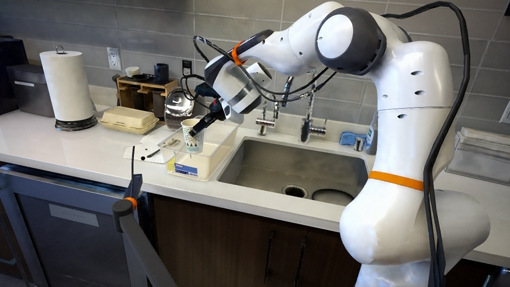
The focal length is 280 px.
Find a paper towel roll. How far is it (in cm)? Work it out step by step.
Pixel: (75, 88)
Edge pixels: (60, 50), (77, 120)
Span in pixels = sqrt((77 - 60)^2 + (120 - 50)^2) = 72 px
Real span: about 29.9 cm
Depth = focal length * real span / span in pixels = 280 * 29.9 / 72 = 116.3 cm
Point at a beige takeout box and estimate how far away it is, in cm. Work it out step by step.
Pixel: (139, 125)
Edge pixels: (103, 115), (154, 125)
Span in pixels = sqrt((154 - 103)^2 + (125 - 115)^2) = 52 px
Real span: about 22.6 cm
Depth = focal length * real span / span in pixels = 280 * 22.6 / 52 = 121.7 cm
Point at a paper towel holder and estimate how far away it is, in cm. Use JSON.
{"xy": [72, 123], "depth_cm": 124.5}
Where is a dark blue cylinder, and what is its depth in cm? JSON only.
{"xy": [159, 71], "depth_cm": 131.1}
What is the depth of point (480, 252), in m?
0.778
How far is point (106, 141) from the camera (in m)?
1.191
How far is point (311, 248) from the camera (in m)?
0.935
